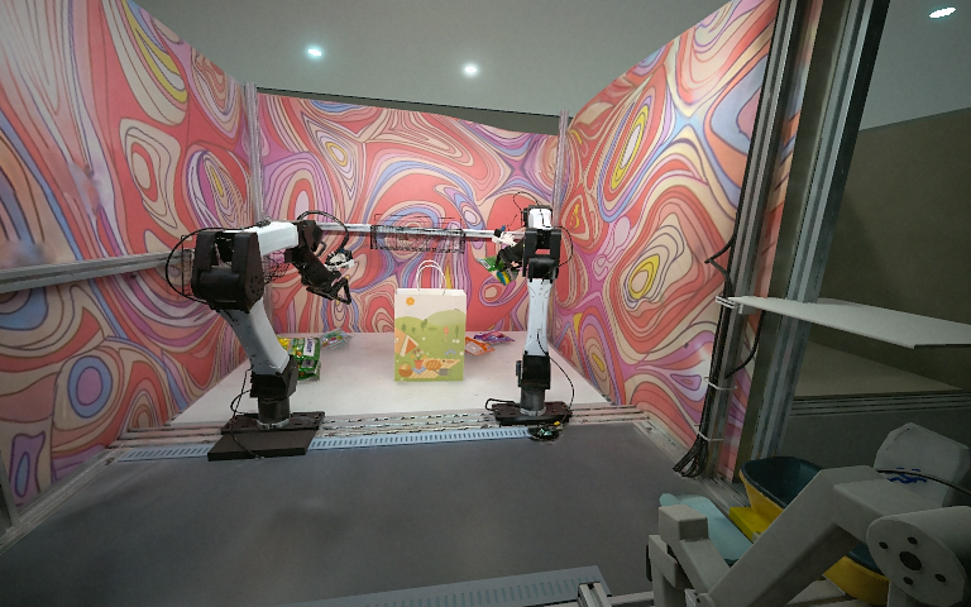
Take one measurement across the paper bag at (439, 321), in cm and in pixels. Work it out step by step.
True span ~ 20.6 cm
Edge pixels: (394, 321), (464, 321)
Apparent span = 464 - 394 = 70 px
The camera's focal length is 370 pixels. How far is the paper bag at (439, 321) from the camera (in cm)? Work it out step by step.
Distance = focal length * true span / apparent span = 370 * 20.6 / 70 = 108.9 cm
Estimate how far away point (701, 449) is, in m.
0.738
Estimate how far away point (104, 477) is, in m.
0.672
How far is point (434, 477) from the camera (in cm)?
71.0
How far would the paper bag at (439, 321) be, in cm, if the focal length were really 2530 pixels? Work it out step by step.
Distance = focal length * true span / apparent span = 2530 * 20.6 / 70 = 744.5 cm
